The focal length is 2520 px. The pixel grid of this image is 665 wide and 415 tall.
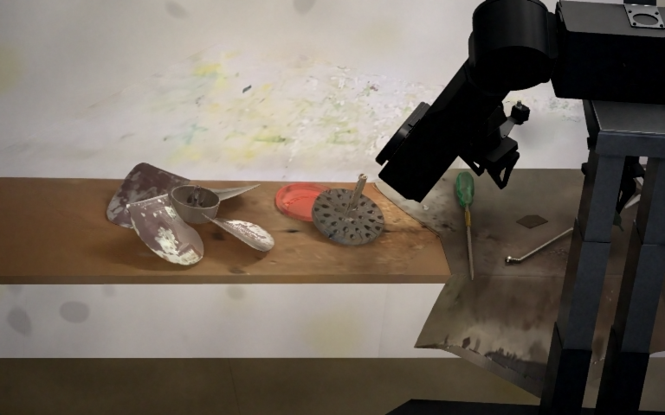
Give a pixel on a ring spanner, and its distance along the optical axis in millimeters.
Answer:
(534,252), 4525 millimeters

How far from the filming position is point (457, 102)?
3.979 m

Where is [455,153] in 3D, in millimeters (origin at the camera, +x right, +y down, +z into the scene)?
(198, -88, 4078)

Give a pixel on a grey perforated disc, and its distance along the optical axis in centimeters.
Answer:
(360, 217), 454.4 centimeters

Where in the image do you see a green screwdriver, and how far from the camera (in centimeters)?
(467, 196), 464.2 centimeters

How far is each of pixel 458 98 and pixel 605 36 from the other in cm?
27.0

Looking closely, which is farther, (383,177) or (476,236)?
(476,236)

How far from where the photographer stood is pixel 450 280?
4441 millimetres

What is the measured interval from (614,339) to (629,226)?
0.613 m

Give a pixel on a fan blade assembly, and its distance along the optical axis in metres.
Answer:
[170, 200], 4.448 metres

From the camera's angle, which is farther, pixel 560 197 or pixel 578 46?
pixel 560 197

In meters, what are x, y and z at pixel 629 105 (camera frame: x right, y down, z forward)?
(0.460, -0.159, 3.895)

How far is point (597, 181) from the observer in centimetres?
387.0

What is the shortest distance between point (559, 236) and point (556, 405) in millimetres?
568

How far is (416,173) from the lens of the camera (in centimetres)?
413.3

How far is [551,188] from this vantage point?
4.742 metres

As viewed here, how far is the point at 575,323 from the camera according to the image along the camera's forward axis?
400.1 cm

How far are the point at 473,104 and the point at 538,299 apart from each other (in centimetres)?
62.7

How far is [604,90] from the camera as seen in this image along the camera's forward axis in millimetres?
3888

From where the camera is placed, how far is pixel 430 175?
4129mm

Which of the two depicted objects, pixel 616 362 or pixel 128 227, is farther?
pixel 128 227
